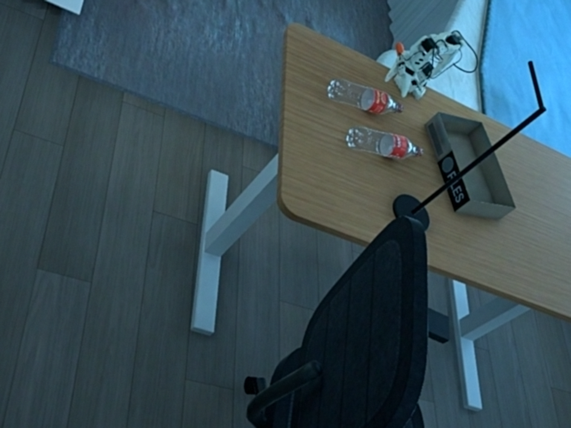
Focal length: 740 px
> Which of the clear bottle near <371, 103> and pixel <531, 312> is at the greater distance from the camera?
pixel <531, 312>
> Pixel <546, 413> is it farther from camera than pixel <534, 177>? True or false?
True.
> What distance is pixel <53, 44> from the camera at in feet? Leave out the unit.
8.7
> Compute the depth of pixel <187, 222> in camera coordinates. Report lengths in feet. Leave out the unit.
8.4
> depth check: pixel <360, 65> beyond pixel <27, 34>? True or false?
False.
